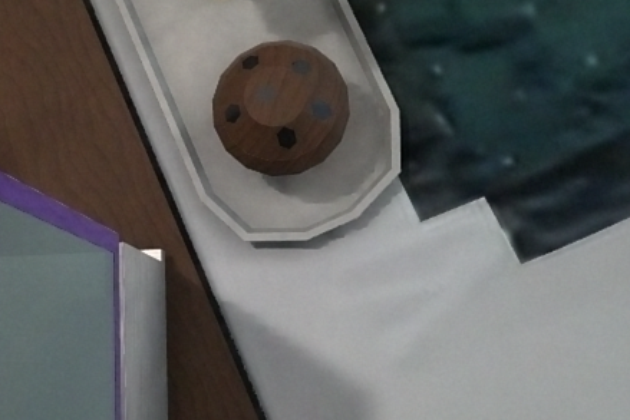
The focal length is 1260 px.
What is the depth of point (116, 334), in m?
0.397
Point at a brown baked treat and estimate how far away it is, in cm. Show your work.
Pixel: (294, 89)
Opposite edges: (212, 108), (350, 108)
Span in the image = 350 − 212 = 138 px
Actual span ≈ 4.8 cm
Depth = focal length × actual span ÷ span in the image = 1260 × 4.8 ÷ 138 = 43.8 cm
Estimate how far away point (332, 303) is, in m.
0.460
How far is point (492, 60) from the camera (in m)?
0.464
